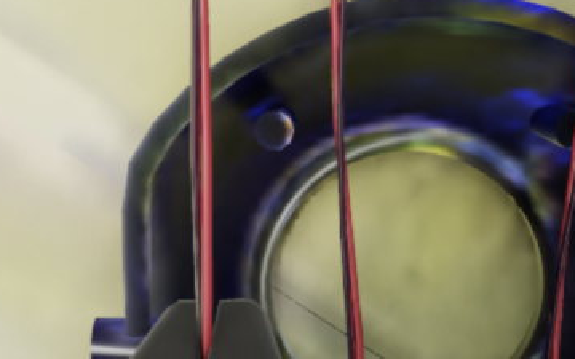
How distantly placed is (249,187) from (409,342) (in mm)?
28

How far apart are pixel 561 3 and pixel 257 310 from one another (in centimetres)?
6.5

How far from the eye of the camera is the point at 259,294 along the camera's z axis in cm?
13.6

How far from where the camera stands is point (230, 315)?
8.7 centimetres

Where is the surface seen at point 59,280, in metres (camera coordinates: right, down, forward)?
(-0.028, 0.012, 0.140)

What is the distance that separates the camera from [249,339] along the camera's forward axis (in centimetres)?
8.3

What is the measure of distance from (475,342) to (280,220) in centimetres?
2.9

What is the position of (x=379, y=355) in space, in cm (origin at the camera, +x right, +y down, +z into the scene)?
(1.1, 2.2, 14.0)

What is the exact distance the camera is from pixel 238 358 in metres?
0.08

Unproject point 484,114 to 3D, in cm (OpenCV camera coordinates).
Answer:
(2.2, -0.7, 13.0)

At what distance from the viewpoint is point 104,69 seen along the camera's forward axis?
0.449 ft

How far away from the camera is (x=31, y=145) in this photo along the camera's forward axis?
138 millimetres

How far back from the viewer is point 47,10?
136 millimetres

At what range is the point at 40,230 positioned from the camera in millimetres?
140

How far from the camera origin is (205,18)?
0.08 m

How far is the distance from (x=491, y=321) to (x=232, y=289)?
0.03 meters
